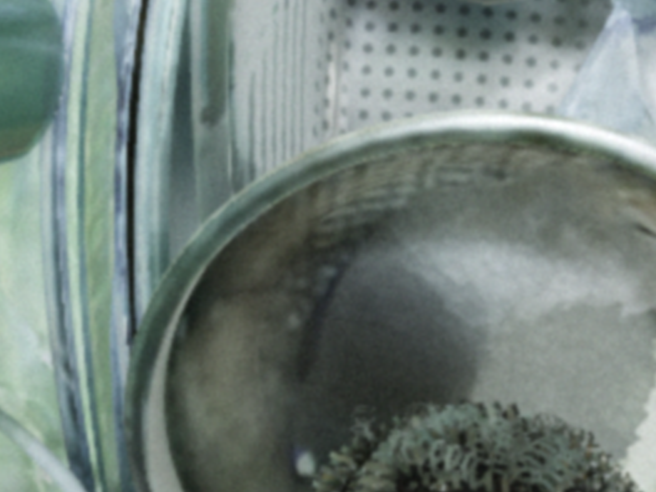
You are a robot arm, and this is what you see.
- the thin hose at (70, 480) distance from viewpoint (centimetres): 18
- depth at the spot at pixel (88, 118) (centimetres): 19
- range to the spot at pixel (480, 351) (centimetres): 20
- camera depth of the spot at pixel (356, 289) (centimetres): 20
